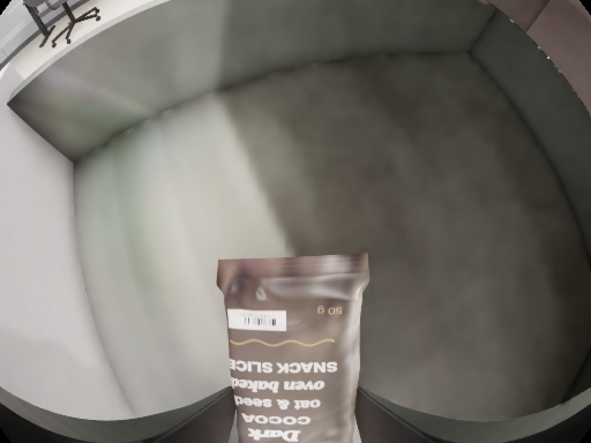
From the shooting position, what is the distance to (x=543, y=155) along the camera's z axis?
0.714ft

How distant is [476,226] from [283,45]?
232mm

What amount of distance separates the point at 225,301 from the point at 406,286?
124mm

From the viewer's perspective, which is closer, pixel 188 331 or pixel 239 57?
pixel 188 331

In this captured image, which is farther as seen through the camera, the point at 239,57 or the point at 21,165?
the point at 239,57

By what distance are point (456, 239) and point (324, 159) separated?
0.408 ft

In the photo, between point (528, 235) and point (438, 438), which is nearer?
point (438, 438)

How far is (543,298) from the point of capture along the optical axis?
6.28 inches

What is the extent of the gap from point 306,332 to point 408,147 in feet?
0.570

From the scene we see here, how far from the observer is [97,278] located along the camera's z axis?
14.4cm

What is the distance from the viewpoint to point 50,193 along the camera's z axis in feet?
0.420

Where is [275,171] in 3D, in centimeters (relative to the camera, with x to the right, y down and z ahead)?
(-1.5, -3.6, 17.7)

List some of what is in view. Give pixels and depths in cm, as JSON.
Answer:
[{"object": "dark brown snack bar", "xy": [308, 389], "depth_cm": 9.0}]

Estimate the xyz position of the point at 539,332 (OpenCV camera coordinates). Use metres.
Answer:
(0.254, 0.116, 0.149)

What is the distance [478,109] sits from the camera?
0.728 feet

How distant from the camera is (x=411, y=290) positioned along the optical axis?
15.8cm

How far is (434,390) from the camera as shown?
13.6 cm

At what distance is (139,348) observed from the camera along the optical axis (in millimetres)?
133
